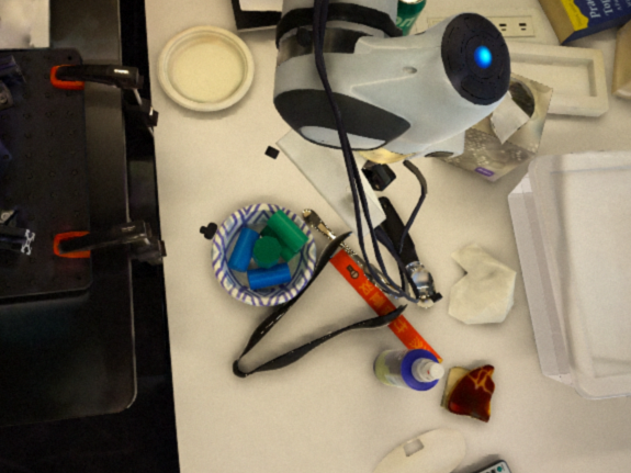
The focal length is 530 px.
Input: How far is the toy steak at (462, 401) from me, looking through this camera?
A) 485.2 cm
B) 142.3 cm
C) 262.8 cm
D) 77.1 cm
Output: D
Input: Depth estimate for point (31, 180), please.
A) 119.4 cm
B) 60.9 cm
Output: B
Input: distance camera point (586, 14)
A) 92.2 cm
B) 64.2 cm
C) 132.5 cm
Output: A
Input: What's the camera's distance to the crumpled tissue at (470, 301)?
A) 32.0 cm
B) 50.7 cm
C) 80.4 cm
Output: C
